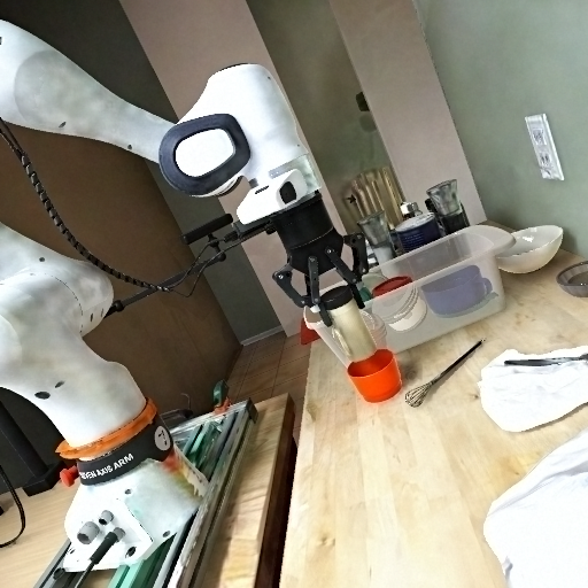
<question>Could you estimate how far the container near (470,284) is from the camera?</question>
<answer>70.3 cm</answer>
<question>Could you estimate how far the surface at (458,481) is from the camera?</question>
<answer>44.7 cm</answer>
<question>Could you estimate how far the crumpled white sheet near (500,385) is from the camera?</question>
<answer>54.3 cm</answer>
<question>Could you estimate how far the surface at (433,230) is from the camera?</question>
<answer>90.5 cm</answer>
<question>Could you estimate how far the black-lidded jar near (354,332) is from the camera?</question>
<answer>62.0 cm</answer>
